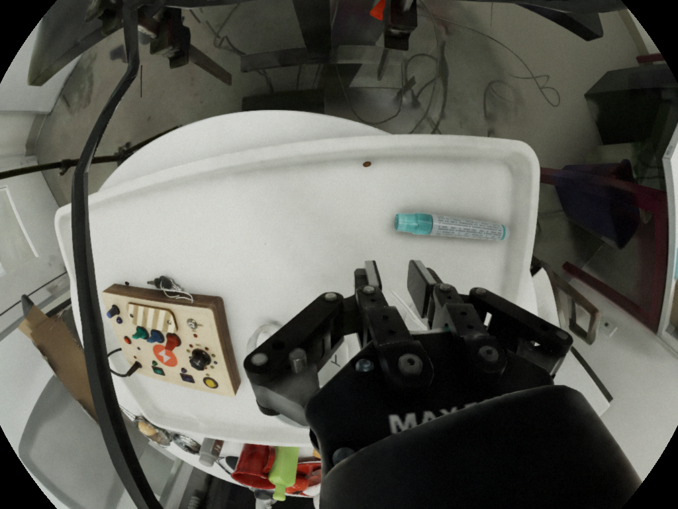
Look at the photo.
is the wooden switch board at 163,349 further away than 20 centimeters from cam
Yes.
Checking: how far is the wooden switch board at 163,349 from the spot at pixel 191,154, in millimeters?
253 millimeters.
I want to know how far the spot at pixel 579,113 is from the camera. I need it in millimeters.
796 millimeters.
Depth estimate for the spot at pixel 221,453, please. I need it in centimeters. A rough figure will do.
44 centimeters.
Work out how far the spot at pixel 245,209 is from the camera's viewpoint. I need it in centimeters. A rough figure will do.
25 centimeters.
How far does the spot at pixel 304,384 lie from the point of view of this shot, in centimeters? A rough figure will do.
8 centimeters.
